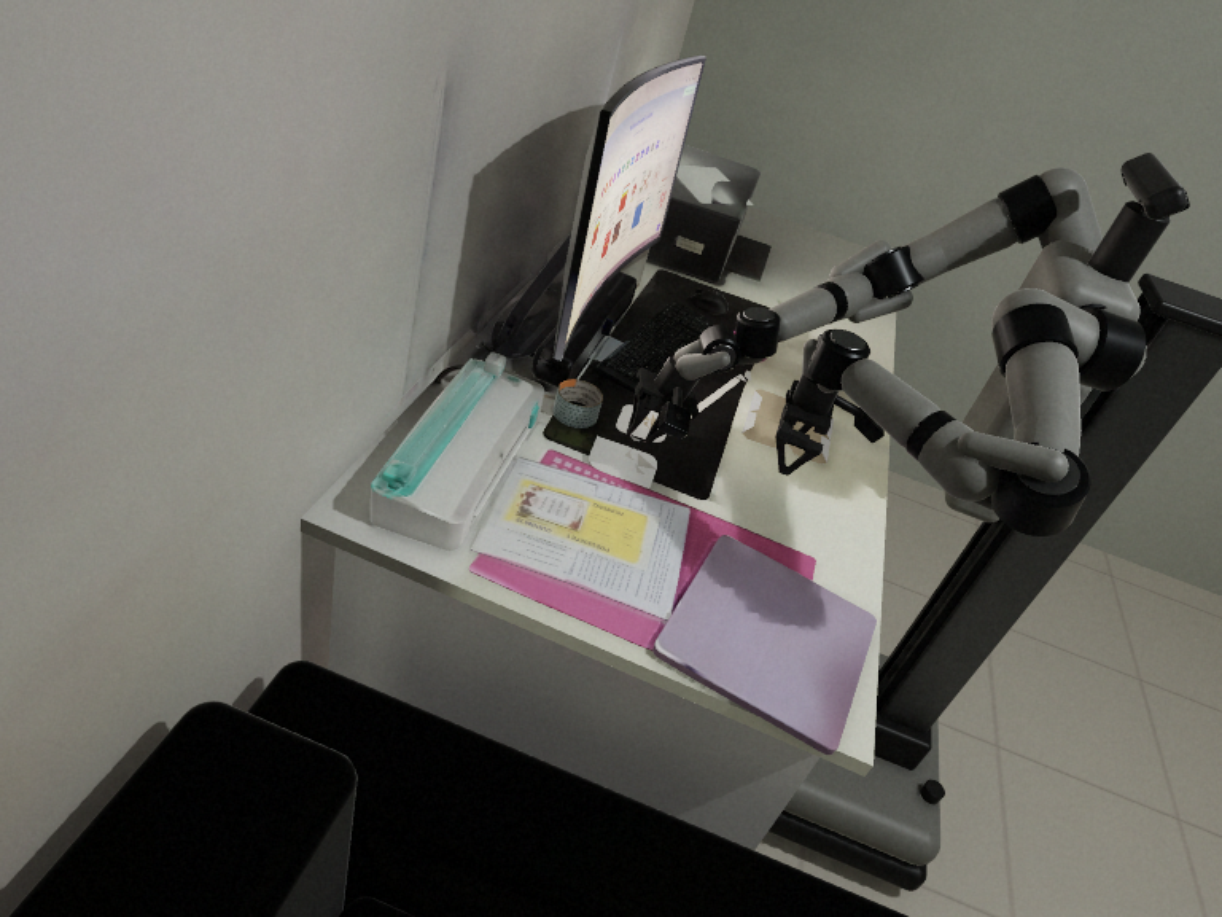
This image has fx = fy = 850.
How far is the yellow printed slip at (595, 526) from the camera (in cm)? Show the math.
True size ≈ 21.8 cm
Edges: (509, 499), (653, 545)
Size in the image = sqrt((653 - 509)^2 + (545 - 499)^2) = 151 px
Distance from the camera = focal length * true size / size in the image = 850 * 21.8 / 151 = 122.7 cm
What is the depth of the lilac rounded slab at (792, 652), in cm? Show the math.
True size ≈ 24.9 cm
Edges: (686, 591), (855, 688)
Size in the image = sqrt((855 - 686)^2 + (688 - 591)^2) = 195 px
Distance from the camera = focal length * true size / size in the image = 850 * 24.9 / 195 = 108.5 cm
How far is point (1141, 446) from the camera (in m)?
1.257
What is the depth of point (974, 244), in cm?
132.7
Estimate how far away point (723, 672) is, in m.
1.061
